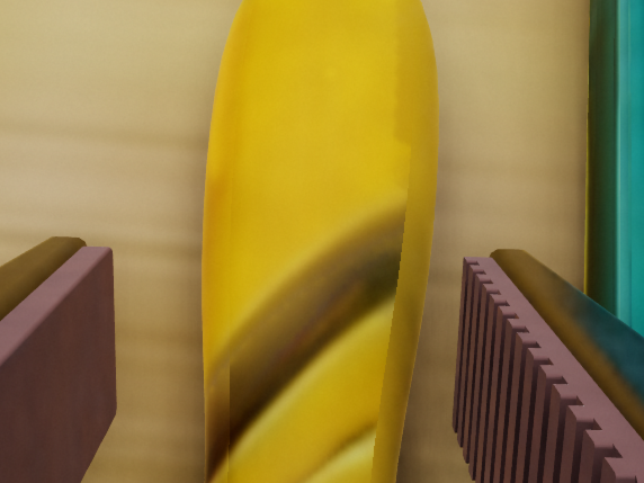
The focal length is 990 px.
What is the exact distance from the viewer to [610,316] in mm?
81

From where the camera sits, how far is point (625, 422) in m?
0.060

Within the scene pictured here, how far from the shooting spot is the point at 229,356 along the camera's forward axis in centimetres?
10.5

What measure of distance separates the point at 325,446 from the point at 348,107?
39mm

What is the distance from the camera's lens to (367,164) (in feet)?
0.364

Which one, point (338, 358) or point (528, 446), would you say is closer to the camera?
point (528, 446)

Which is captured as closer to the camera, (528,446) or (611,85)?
(528,446)

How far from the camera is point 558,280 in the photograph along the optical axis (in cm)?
9.3

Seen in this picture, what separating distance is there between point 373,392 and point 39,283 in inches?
1.41

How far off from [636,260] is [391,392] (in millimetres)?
32

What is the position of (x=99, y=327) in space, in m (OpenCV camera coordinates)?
(-0.023, 0.009, 0.100)

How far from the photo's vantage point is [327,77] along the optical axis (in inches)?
4.51

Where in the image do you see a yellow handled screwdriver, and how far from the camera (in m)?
(329, 369), 0.101 m

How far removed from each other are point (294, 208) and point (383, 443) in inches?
1.06

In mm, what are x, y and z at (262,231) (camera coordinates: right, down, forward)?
(-6, -1, 108)

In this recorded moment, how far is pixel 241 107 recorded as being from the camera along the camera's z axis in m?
0.117

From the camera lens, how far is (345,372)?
0.334 ft
